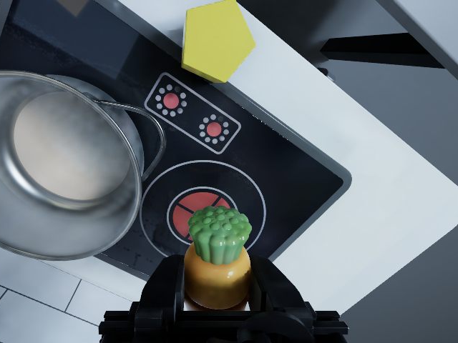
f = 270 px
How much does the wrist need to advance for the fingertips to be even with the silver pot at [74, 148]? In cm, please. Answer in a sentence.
For the fingertips to be even with the silver pot, the arm must advance 6.3 centimeters.
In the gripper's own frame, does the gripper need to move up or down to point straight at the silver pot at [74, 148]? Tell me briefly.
Go up.
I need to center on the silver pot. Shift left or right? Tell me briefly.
The silver pot is positioned to the gripper's left.
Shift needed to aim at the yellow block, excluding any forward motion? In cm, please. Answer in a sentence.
To aim the arm at the yellow block, jog it 0.1 centimeters left and 12.1 centimeters up.
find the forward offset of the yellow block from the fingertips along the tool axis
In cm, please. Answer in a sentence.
Along the gripper's pointing direction, the yellow block lies ahead of the fingertips by 1.0 centimeters.
